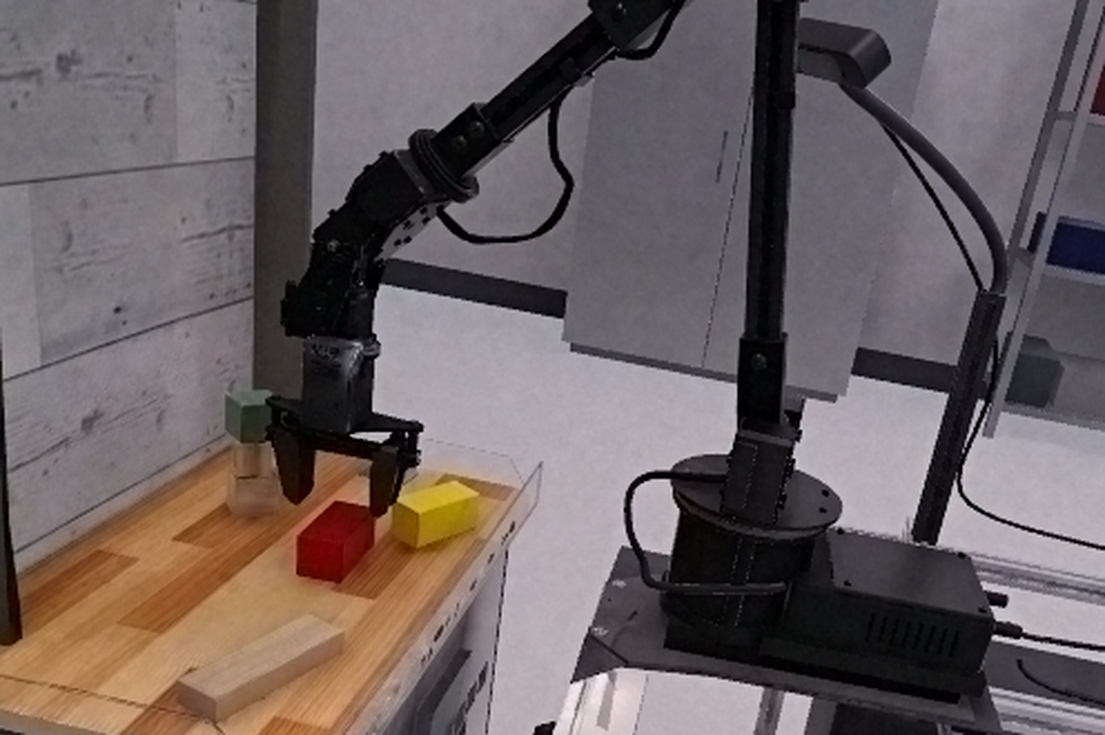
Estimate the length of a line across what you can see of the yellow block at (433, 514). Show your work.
Real size ≈ 6.6 cm
Edge pixels: (390, 528), (478, 501)
Size in the image = √((478 − 390)² + (528 − 501)²) = 92 px
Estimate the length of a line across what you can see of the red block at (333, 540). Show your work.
Real size ≈ 3.8 cm
Edge pixels: (314, 521), (356, 563)
Size in the image = √((356 − 314)² + (563 − 521)²) = 59 px
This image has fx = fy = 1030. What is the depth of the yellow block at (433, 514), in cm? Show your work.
Distance = focal length × real size ÷ size in the image = 1030 × 6.6 ÷ 92 = 73.9 cm
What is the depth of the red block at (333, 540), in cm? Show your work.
Distance = focal length × real size ÷ size in the image = 1030 × 3.8 ÷ 59 = 66.3 cm
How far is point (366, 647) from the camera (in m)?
0.605
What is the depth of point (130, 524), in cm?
69.4
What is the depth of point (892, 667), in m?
0.603
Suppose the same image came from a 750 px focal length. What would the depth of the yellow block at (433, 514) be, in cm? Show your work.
Distance = focal length × real size ÷ size in the image = 750 × 6.6 ÷ 92 = 53.8 cm
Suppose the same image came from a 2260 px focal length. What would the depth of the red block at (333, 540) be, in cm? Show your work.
Distance = focal length × real size ÷ size in the image = 2260 × 3.8 ÷ 59 = 145.6 cm
